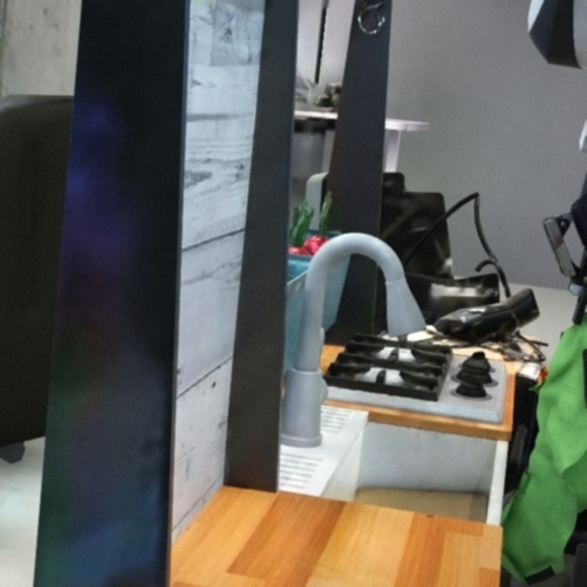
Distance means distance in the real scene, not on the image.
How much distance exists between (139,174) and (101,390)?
0.432 feet

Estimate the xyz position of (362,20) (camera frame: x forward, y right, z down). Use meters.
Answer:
(1.678, 0.095, -0.374)

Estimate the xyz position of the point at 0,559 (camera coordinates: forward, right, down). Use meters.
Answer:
(2.297, -0.549, 0.500)

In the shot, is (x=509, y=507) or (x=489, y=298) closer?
(x=509, y=507)

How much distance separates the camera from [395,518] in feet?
3.427

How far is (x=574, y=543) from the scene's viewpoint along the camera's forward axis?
8.588ft

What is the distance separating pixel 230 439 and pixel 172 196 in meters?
0.412

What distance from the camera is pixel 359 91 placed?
169.2cm

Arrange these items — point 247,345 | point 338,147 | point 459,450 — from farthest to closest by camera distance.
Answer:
point 338,147
point 459,450
point 247,345

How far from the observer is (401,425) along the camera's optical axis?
1.391m

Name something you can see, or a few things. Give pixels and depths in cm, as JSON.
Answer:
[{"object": "toy radish", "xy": [301, 221], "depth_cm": 150.5}, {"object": "stove knob", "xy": [471, 389], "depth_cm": 144.8}]

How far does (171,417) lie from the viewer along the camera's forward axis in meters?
0.729

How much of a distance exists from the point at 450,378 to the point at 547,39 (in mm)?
572

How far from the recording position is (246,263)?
1.053 metres

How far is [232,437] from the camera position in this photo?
3.534ft

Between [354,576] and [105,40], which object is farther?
[354,576]

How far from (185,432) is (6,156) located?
186.6 centimetres

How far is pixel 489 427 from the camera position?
1.376m
